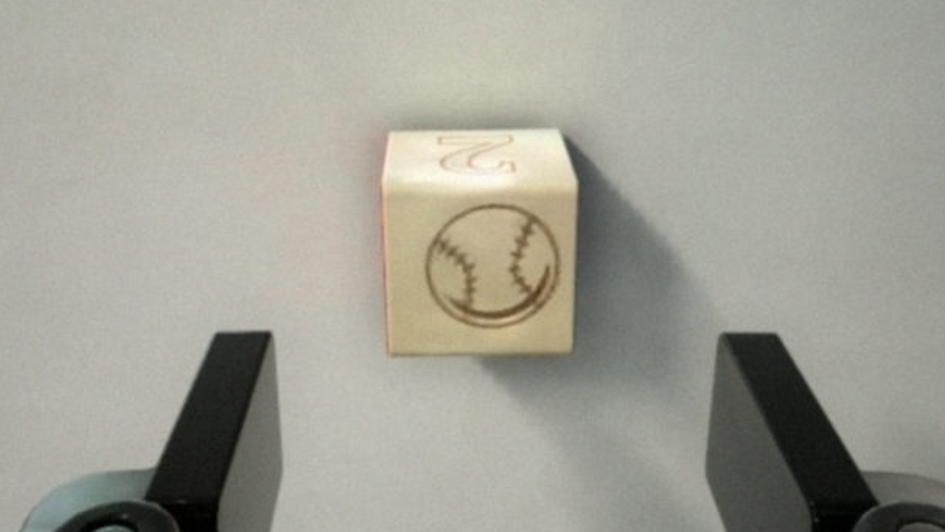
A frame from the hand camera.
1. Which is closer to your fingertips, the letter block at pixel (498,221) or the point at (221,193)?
The letter block at pixel (498,221).
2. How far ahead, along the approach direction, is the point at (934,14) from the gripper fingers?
~2.5 inches.
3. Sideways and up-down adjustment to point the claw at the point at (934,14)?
Right by 3.0 inches / up by 1.4 inches.
